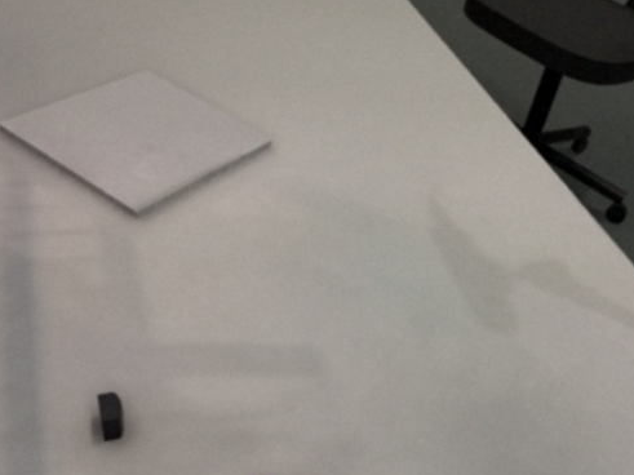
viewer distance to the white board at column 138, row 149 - 51.9 cm
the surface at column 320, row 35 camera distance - 73.5 cm
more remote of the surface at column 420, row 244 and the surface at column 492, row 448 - the surface at column 420, row 244
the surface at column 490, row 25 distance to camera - 167.6 cm
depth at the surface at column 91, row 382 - 36.1 cm
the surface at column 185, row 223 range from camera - 47.0 cm
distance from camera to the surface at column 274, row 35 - 71.8 cm
